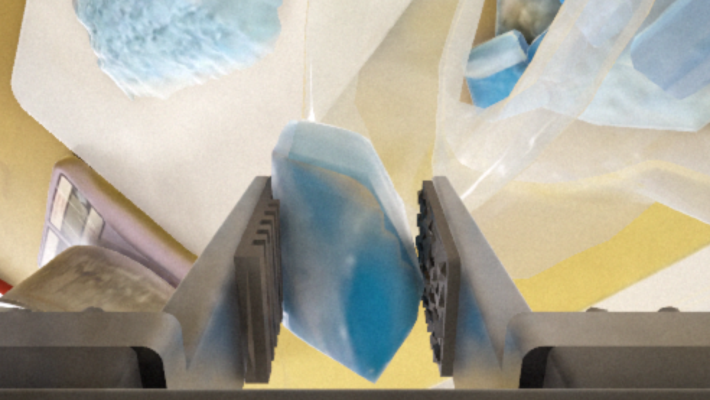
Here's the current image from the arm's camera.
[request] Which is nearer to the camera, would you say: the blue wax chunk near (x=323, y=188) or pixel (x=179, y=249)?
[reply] The blue wax chunk near (x=323, y=188)
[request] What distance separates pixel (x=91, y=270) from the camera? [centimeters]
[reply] Around 40 cm
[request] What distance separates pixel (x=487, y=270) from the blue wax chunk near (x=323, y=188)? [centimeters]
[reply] Around 4 cm
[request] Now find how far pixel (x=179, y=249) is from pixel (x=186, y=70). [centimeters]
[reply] Around 16 cm
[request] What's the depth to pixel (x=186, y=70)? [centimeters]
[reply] Around 34 cm
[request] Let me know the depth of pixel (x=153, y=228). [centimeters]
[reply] Around 44 cm
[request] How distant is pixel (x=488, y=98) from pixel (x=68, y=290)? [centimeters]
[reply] Around 30 cm
